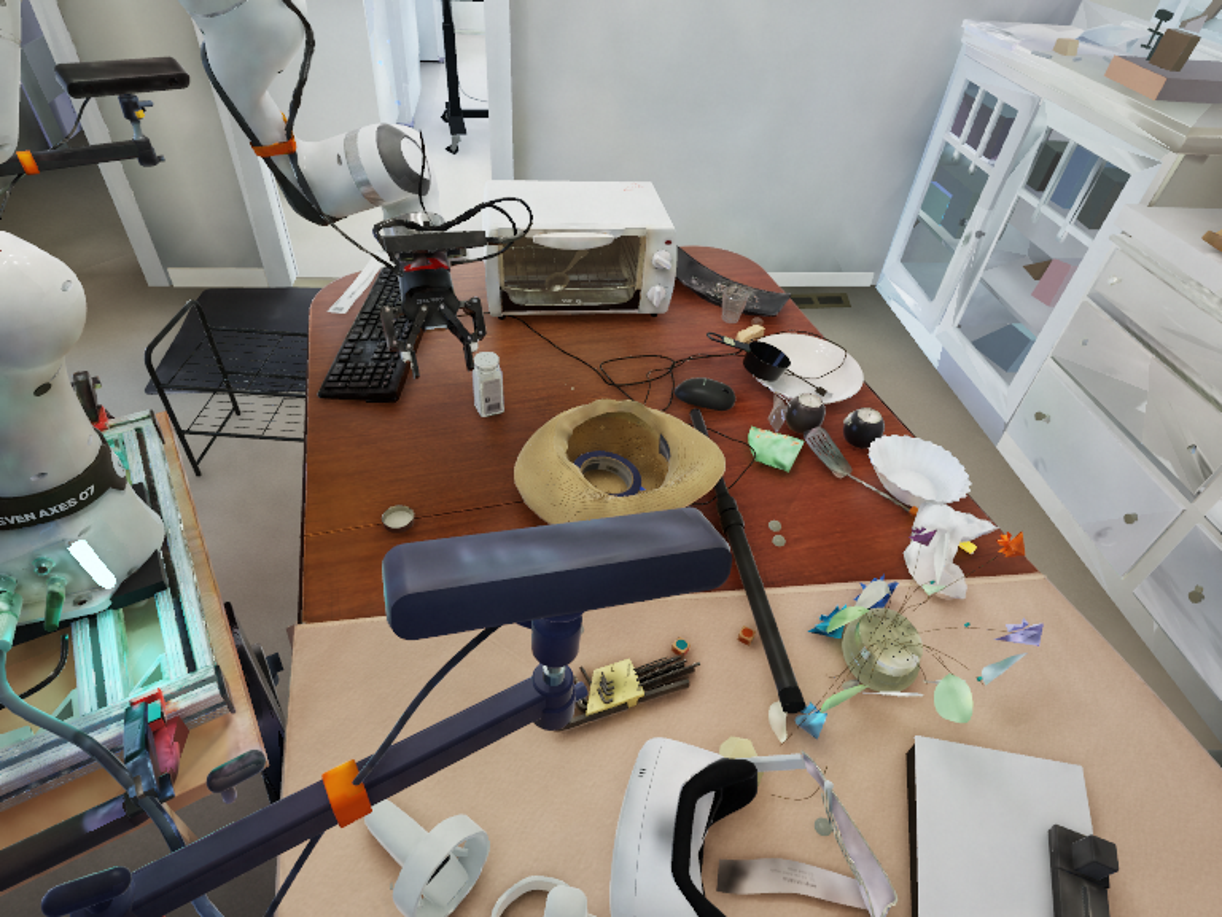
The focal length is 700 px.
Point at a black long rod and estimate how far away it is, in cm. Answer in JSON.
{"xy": [778, 658], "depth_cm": 83.2}
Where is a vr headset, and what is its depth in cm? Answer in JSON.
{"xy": [713, 784], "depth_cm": 67.0}
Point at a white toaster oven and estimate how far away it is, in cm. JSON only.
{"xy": [591, 231], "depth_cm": 129.7}
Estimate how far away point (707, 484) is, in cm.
92.3
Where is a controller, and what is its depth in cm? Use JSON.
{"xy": [428, 854], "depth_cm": 60.2}
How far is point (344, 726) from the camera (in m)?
0.781
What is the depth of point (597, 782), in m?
0.756
